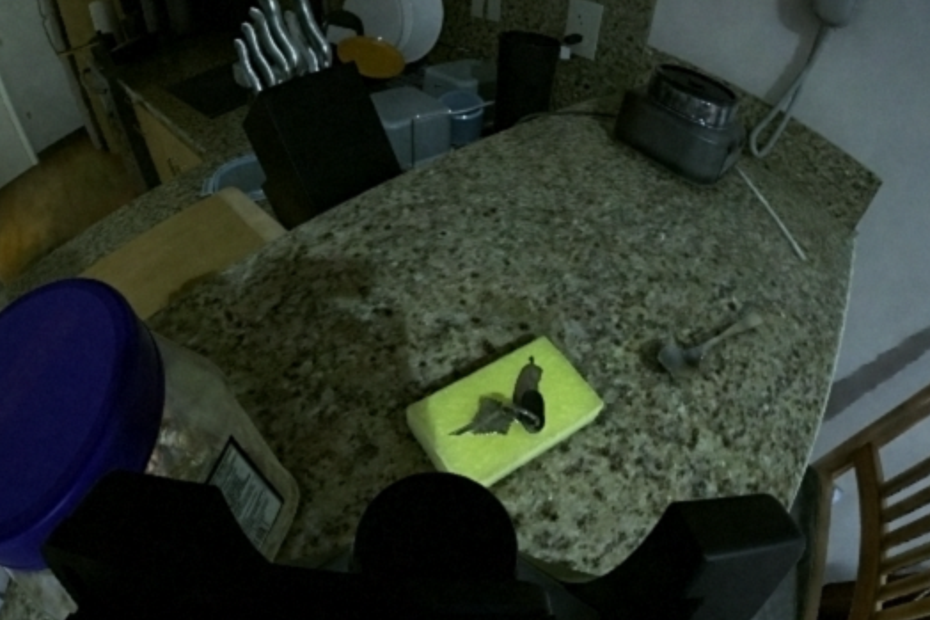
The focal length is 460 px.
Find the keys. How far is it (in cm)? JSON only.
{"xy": [531, 407], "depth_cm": 28.3}
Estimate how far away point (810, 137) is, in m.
0.468
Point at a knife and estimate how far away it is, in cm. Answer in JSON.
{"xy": [323, 61], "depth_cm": 44.6}
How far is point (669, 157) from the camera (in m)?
0.489
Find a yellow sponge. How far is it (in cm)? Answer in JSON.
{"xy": [574, 411], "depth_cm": 28.7}
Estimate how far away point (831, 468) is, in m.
0.614
